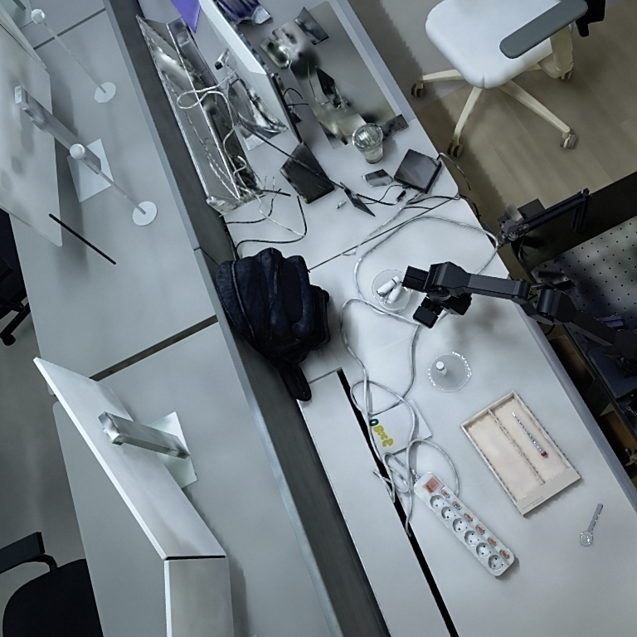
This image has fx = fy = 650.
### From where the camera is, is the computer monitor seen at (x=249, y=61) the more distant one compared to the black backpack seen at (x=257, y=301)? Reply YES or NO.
YES

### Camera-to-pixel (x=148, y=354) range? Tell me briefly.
3.03 m from the camera.

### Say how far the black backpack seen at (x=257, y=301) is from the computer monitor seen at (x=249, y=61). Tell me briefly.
Straight line: 0.80 m.

